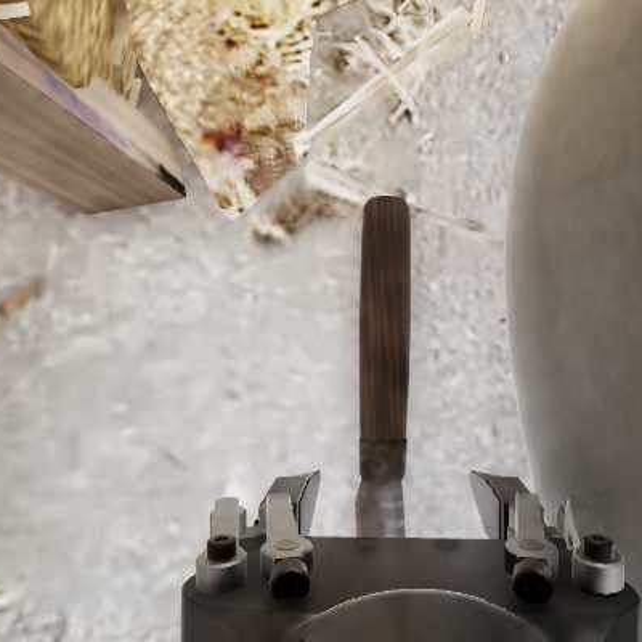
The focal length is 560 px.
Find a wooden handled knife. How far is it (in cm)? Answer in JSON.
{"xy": [376, 363], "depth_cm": 27.1}
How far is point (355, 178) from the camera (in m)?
0.300
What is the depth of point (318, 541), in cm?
13.5
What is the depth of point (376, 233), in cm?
27.8
